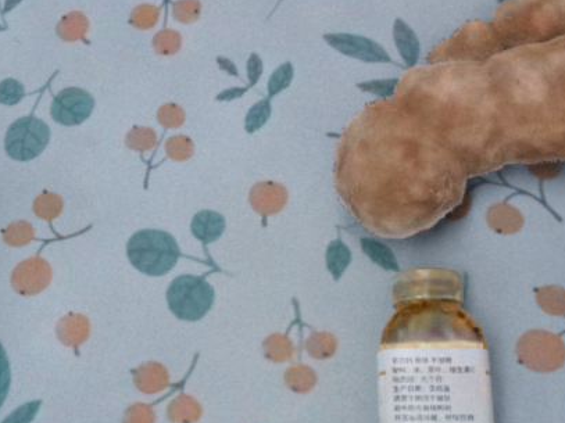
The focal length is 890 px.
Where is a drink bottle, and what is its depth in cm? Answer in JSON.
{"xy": [417, 366], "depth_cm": 47.3}
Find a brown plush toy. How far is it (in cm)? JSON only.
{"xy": [397, 169], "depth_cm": 49.5}
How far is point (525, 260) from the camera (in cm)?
54.0
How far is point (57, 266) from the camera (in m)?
0.591
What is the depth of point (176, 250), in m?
0.580
